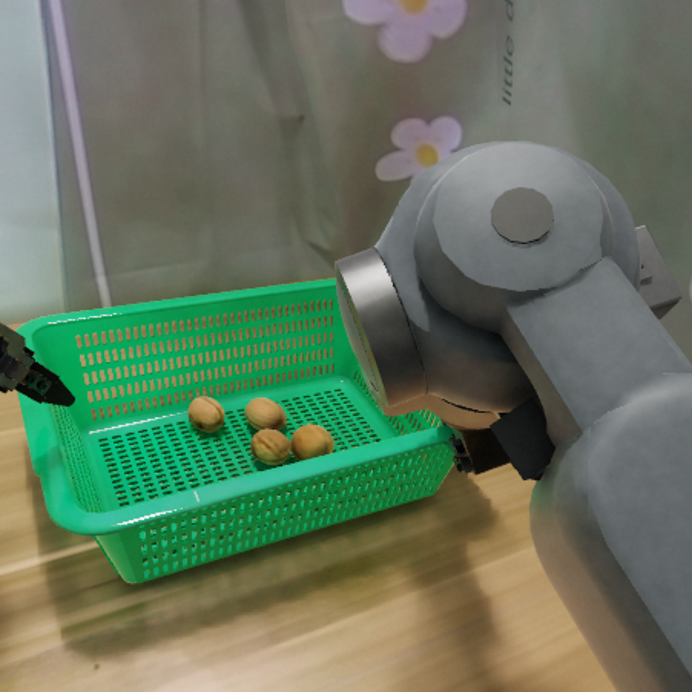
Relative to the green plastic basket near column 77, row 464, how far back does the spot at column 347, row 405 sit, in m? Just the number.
0.185
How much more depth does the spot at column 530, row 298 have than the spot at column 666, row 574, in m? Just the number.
0.037
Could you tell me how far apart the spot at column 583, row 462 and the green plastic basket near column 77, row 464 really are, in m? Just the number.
0.424
